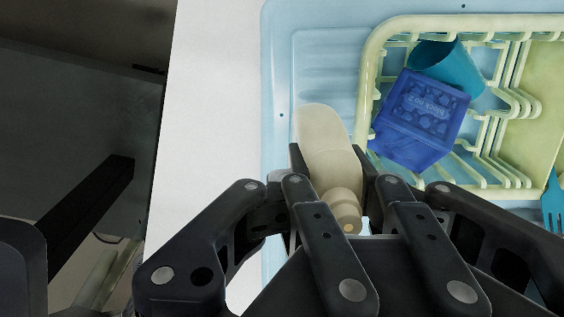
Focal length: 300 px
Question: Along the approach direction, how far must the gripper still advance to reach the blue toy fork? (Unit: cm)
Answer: 4.4 cm ahead.

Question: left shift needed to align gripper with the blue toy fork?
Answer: Nope

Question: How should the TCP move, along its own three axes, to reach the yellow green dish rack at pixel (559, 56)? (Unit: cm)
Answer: That's 18.5 cm right, 4.7 cm up and 6.8 cm forward.

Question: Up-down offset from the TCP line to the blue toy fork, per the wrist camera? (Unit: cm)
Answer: Shift 6.0 cm down to line up.

